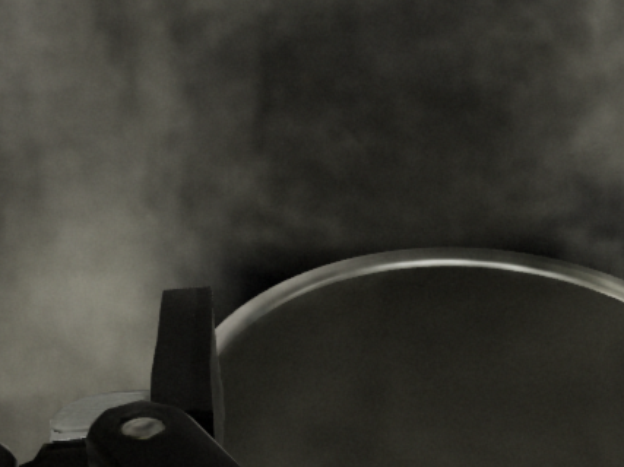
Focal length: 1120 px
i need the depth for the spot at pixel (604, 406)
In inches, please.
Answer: 8.2
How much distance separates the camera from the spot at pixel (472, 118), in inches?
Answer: 7.8
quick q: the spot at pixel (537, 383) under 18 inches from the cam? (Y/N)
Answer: Y
